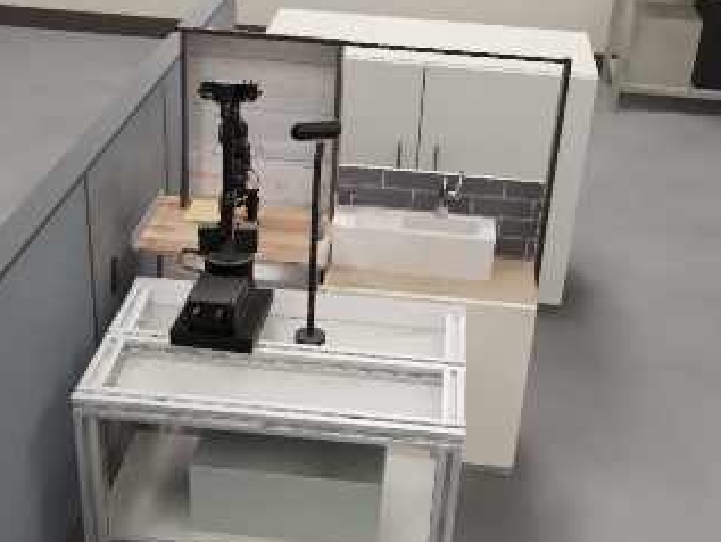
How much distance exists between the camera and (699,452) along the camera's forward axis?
2.67m

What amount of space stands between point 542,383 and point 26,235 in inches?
59.63

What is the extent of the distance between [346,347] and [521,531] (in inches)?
24.50

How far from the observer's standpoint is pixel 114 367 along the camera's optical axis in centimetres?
197.7

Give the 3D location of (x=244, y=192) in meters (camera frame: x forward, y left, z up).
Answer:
(2.325, 0.240, 0.161)

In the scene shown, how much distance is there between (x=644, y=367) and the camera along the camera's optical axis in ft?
9.83

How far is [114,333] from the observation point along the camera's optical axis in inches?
80.27

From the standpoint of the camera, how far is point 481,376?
7.956ft

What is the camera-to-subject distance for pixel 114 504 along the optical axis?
2.10 meters

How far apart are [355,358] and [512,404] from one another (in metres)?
0.59

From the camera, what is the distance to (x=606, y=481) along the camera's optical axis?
2550mm

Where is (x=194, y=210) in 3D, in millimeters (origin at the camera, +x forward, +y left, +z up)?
(2470, 365, 132)

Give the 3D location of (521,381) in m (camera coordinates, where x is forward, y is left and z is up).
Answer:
(2.420, -0.350, -0.240)

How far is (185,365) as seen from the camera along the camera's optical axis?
2.02m

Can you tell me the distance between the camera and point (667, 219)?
12.650 ft

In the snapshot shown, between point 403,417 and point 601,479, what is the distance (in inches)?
35.24

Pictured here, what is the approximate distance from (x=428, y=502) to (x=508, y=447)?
1.322ft
